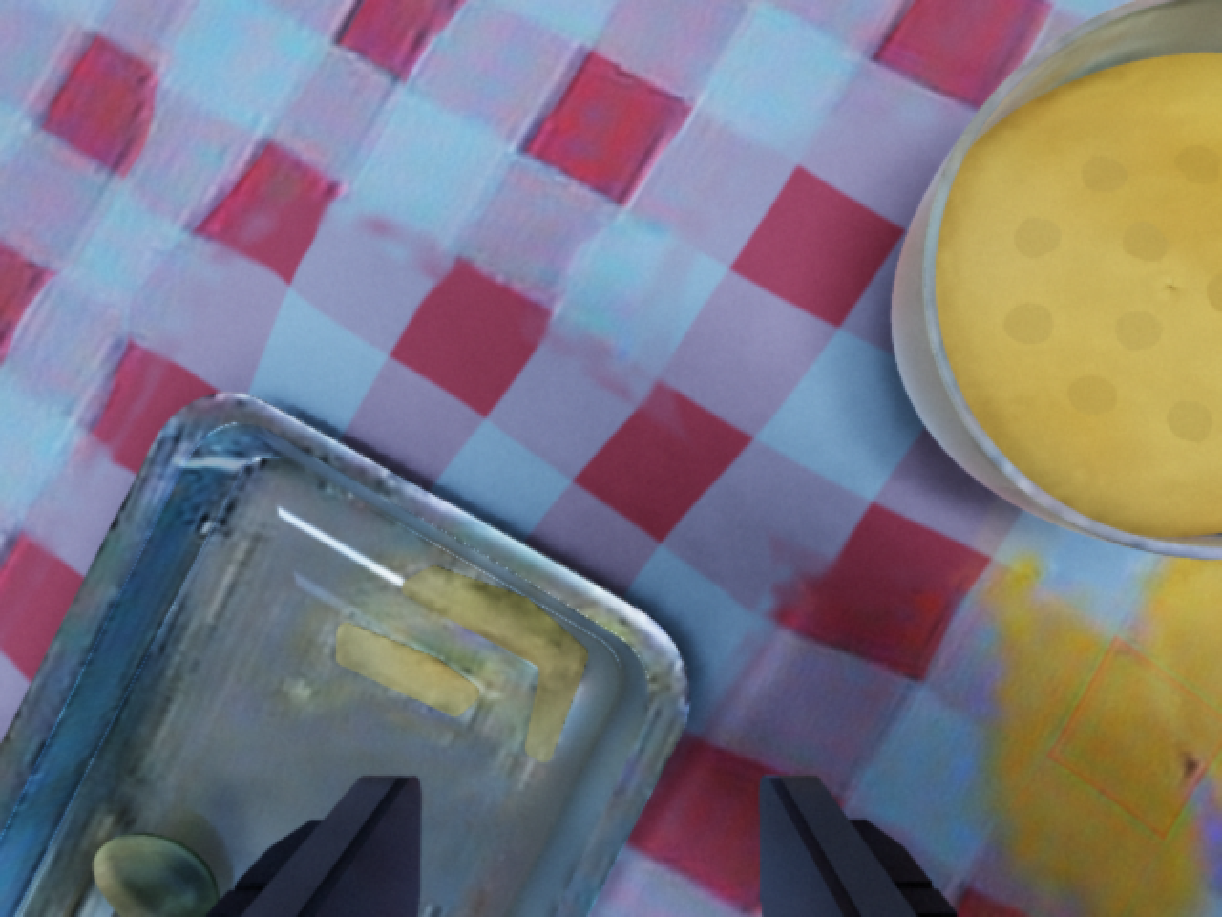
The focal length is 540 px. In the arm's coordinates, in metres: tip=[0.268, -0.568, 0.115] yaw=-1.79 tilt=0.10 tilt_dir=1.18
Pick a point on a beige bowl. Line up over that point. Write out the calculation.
Beige bowl: pixel (1175, 29)
Going straight down, the gripper lands at: (629, 651)
Gap right in the image ≈ 0.121 m
Gap up in the image ≈ 0.148 m
Image right, in the arm's axes = (cos(yaw), sin(yaw)) = (cos(-1.79), sin(-1.79)) = (-0.217, -0.976)
Image up, in the arm's axes = (-sin(yaw), cos(yaw)) = (0.976, -0.217)
Move = gap right × image right + gap up × image up = 0.121 × (-0.217, -0.976) + 0.148 × (0.976, -0.217) = (0.118, -0.150) m
New position = tip + move = (0.268, -0.568) + (0.118, -0.150) = (0.386, -0.718) m
Distance to move = √(0.118² + (-0.150)²) = 0.191 m
Lined up before moving (within 0.02 m)? 0.191 ≥ 0.02, so no
